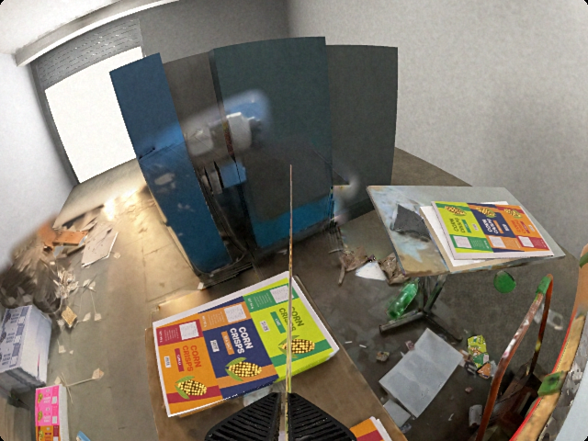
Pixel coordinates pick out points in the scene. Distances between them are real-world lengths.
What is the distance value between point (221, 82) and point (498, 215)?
1.421m

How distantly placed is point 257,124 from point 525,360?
2.196 metres

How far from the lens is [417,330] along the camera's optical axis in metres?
1.277

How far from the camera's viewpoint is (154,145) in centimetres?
109.5

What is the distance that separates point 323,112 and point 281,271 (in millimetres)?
1127

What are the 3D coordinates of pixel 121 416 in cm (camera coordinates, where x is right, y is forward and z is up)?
(-102.7, 91.7, -116.9)

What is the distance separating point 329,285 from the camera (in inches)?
64.56

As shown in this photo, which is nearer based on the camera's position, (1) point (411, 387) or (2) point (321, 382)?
(2) point (321, 382)

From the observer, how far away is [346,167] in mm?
1882

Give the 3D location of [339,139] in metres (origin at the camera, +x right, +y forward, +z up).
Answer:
(0.324, 1.709, 0.579)

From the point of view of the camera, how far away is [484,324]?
1184 mm

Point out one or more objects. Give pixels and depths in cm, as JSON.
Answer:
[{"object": "colourful printed sheet", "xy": [516, 236], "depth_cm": 67.6}, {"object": "large white sheet", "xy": [442, 360], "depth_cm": 108.4}, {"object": "red rail", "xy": [519, 334], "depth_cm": 45.5}]

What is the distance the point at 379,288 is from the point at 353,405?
3.826ft

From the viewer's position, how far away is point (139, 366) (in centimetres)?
120.9

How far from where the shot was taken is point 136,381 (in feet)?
3.675

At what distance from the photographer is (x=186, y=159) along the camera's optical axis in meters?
1.215

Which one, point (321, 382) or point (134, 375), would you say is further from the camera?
point (134, 375)

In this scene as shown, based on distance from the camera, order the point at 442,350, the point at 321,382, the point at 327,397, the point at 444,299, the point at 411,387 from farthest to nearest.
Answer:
the point at 444,299 → the point at 442,350 → the point at 411,387 → the point at 321,382 → the point at 327,397
